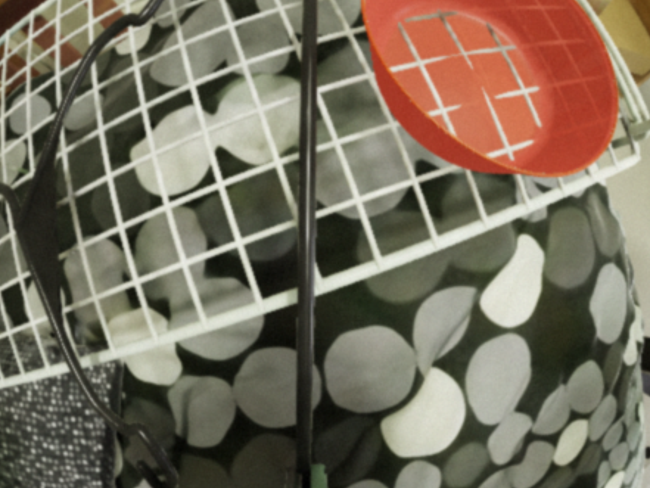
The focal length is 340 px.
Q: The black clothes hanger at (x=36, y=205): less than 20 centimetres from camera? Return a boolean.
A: True
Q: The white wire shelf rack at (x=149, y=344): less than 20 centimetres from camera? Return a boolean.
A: True
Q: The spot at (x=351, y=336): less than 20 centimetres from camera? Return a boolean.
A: False
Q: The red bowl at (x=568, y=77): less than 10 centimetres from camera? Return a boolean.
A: False
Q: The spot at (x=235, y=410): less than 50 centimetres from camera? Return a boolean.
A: True
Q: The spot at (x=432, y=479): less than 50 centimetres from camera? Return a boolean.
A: True
